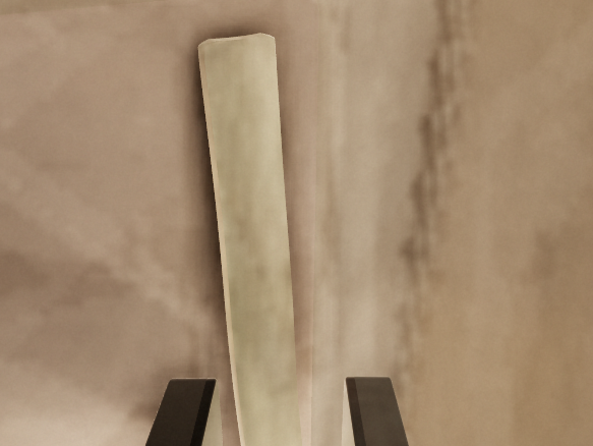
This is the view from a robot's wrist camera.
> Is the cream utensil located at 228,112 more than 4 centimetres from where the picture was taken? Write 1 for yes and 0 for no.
1
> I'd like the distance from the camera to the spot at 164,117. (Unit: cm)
6.8 centimetres.
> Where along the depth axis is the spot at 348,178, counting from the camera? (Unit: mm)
85 millimetres.
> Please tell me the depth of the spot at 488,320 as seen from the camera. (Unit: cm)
9.4 centimetres.
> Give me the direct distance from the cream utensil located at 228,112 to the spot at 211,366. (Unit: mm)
44 millimetres.
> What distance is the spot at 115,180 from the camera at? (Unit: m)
0.069 metres.
